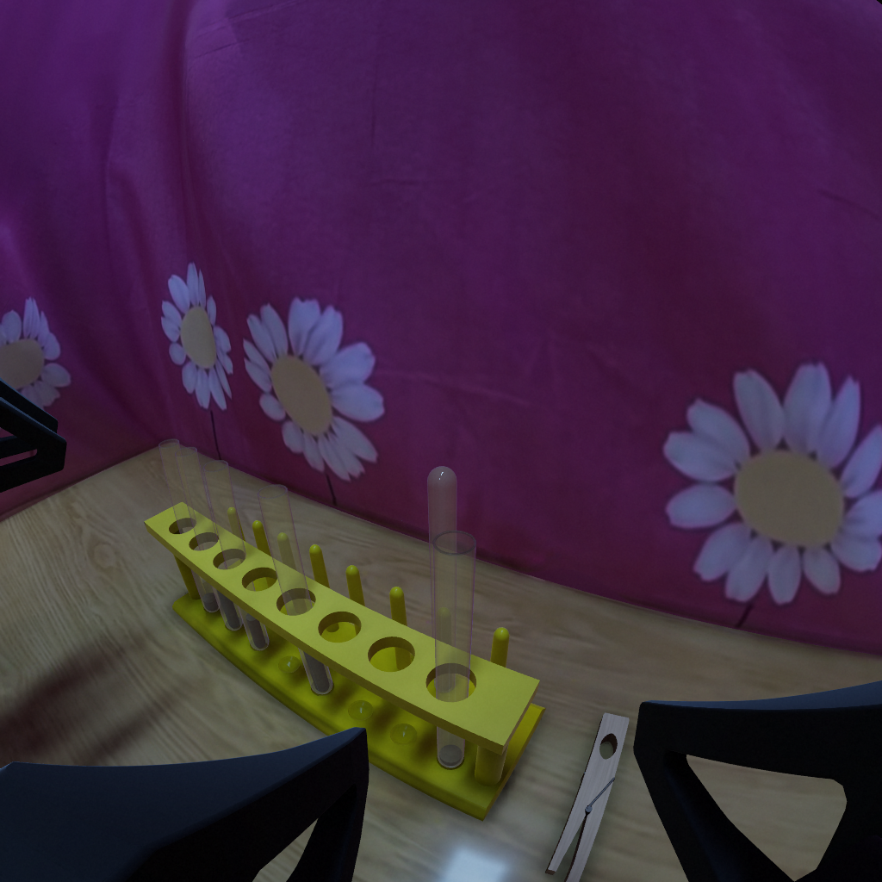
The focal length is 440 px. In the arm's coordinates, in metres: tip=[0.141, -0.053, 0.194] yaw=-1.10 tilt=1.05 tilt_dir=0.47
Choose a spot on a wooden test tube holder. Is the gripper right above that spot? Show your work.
Wooden test tube holder: pixel (606, 769)
Spot straight below the gripper: (473, 874)
Offset right in the picture: about 0.077 m
Offset up in the picture: about 0.052 m
Picture right, in the arm's axes = (cos(yaw), sin(yaw)) = (cos(-1.10), sin(-1.10)) = (0.454, -0.891)
Picture up, in the arm's axes = (-sin(yaw), cos(yaw)) = (0.891, 0.454)
Move = offset right * picture right + offset up * picture up = 0.077 * (0.454, -0.891) + 0.052 * (0.891, 0.454) = (0.081, -0.045) m
Goal = tip + move = (0.141, -0.053) + (0.081, -0.045) = (0.222, -0.098) m
Distance to move = sqrt(0.081^2 + (-0.045)^2) = 0.093 m
Lined up (within 0.02 m)? 0.093 >= 0.02, so no
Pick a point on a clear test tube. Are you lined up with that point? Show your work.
Clear test tube: pixel (456, 620)
Spot straight below the gripper: (473, 874)
Offset right in the picture: about -0.008 m
Offset up in the picture: about 0.069 m
Picture right, in the arm's axes = (cos(yaw), sin(yaw)) = (cos(-1.10), sin(-1.10)) = (0.454, -0.891)
Picture up, in the arm's axes = (-sin(yaw), cos(yaw)) = (0.891, 0.454)
Move = offset right * picture right + offset up * picture up = -0.008 * (0.454, -0.891) + 0.069 * (0.891, 0.454) = (0.058, 0.038) m
Goal = tip + move = (0.141, -0.053) + (0.058, 0.038) = (0.199, -0.015) m
Distance to move = sqrt(0.058^2 + 0.038^2) = 0.069 m
Lined up (within 0.02 m)? 0.069 >= 0.02, so no
